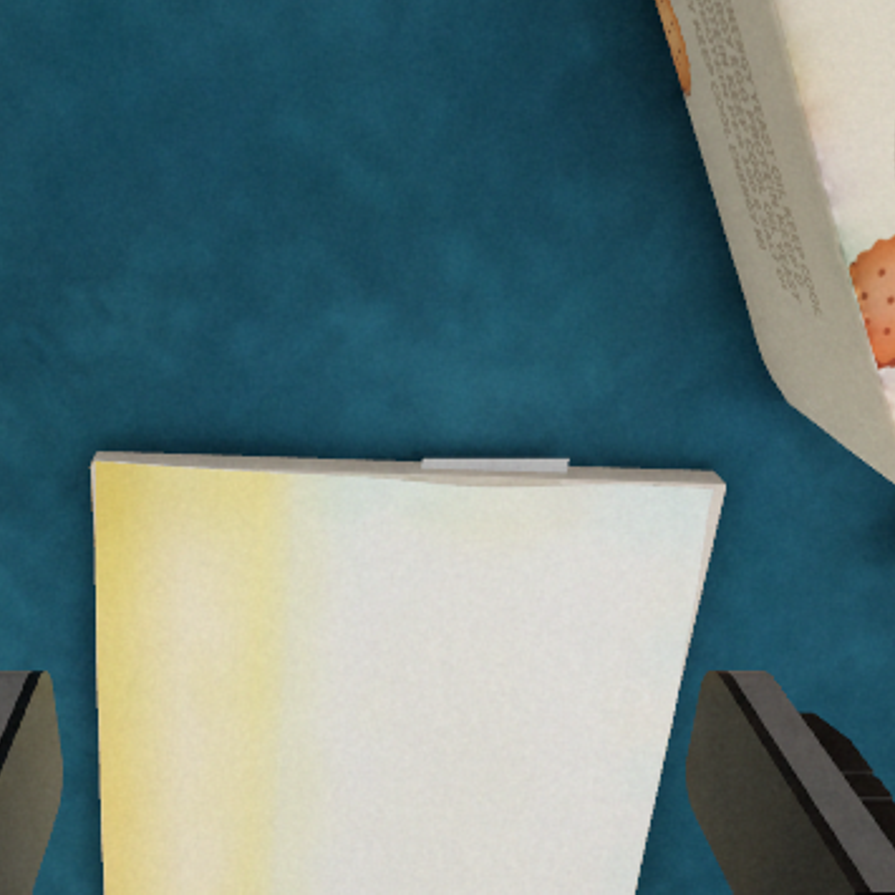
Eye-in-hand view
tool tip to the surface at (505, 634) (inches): 4.4
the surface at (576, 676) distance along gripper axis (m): 0.092
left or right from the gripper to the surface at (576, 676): right
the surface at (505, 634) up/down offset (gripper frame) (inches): 2.1 down
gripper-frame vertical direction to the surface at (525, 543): down
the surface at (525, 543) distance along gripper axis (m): 0.091
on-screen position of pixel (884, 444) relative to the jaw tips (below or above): above
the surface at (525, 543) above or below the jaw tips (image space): above
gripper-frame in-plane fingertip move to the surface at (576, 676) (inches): 2.3 right; 2.6 down
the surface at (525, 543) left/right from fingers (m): 0.042 right
